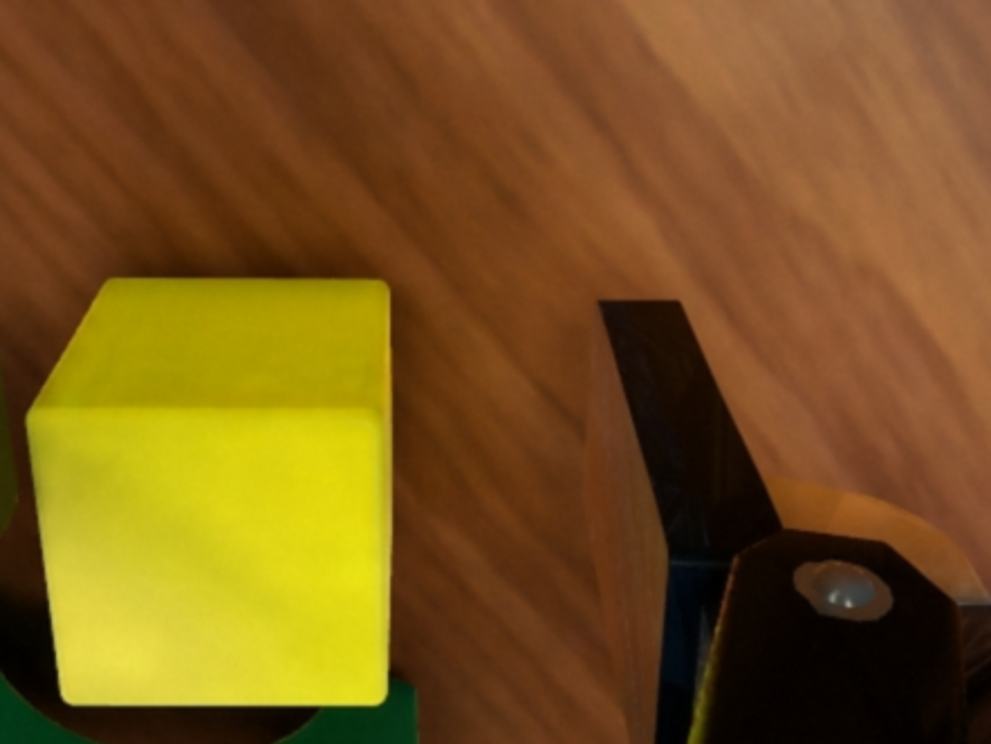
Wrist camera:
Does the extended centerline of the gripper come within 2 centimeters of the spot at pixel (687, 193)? no
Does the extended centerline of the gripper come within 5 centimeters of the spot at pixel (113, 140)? yes
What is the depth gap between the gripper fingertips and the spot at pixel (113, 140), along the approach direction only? About 1.5 centimeters along the axis.
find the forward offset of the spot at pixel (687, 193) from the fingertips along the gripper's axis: Still 1.6 centimeters.
